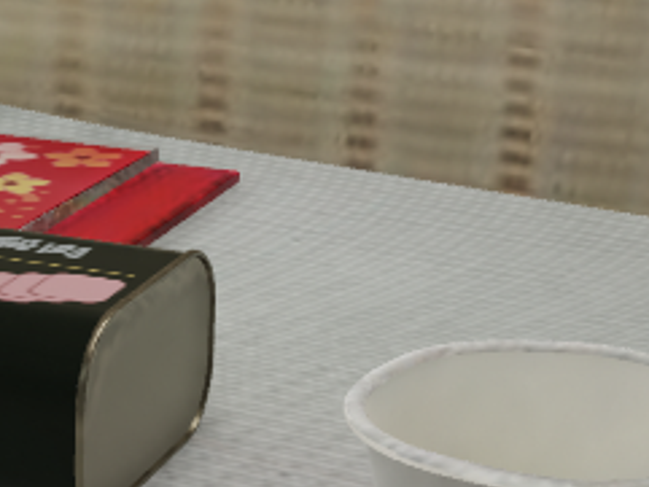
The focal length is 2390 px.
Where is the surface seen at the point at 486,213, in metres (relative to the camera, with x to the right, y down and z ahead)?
(0.057, -0.010, 0.848)

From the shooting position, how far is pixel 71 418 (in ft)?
1.793

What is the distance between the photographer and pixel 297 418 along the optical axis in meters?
0.642

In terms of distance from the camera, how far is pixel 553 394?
46.5 cm

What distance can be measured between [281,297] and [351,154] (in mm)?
224

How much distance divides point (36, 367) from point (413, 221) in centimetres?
30.4

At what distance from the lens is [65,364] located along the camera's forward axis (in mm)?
547

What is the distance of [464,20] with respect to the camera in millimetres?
934

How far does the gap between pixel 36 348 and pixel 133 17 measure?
0.434 metres

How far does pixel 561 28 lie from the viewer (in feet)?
3.038

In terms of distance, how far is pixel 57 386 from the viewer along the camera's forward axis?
54.6 centimetres

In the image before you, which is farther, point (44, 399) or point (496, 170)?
point (496, 170)

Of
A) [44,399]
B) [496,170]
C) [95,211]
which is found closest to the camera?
[44,399]

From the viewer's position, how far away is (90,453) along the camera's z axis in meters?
0.554

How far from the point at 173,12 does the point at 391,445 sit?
57.3cm

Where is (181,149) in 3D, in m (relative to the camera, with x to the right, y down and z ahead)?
(-0.055, -0.036, 0.918)
